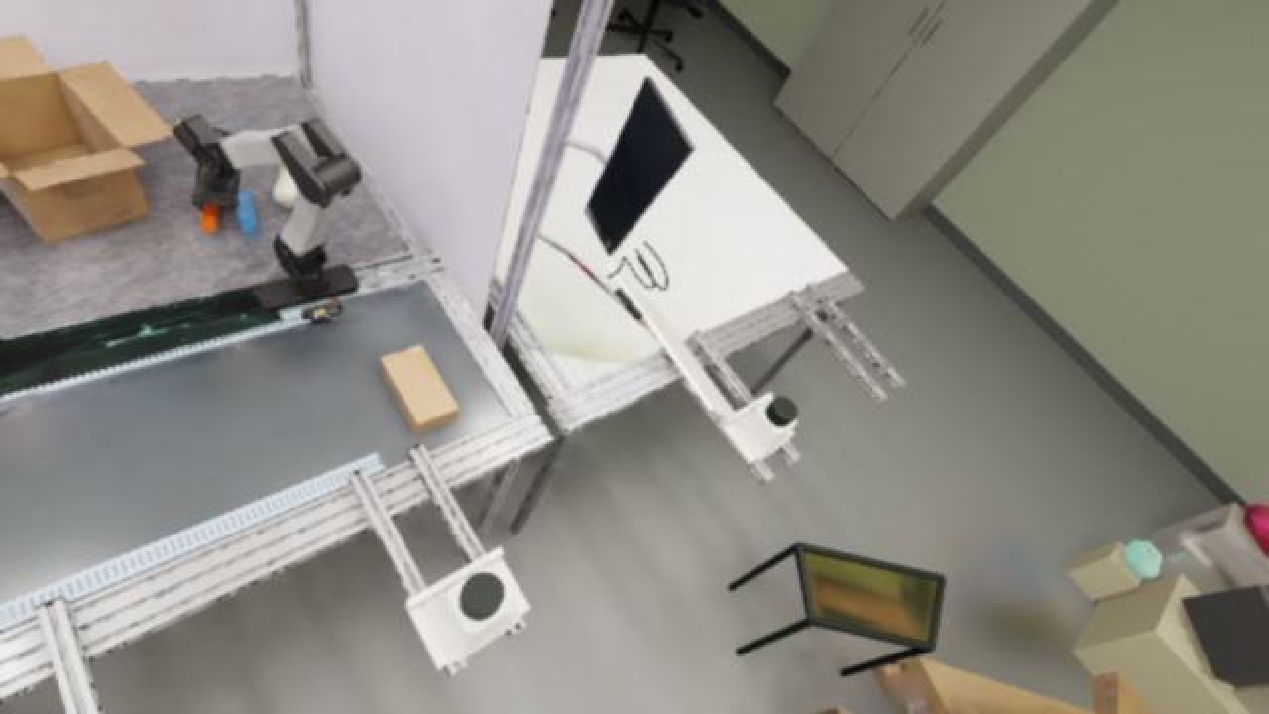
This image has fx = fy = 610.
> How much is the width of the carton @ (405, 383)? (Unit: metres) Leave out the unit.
0.10
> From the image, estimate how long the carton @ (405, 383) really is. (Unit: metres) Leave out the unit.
0.19
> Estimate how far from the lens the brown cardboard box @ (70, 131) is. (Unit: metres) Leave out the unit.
1.34
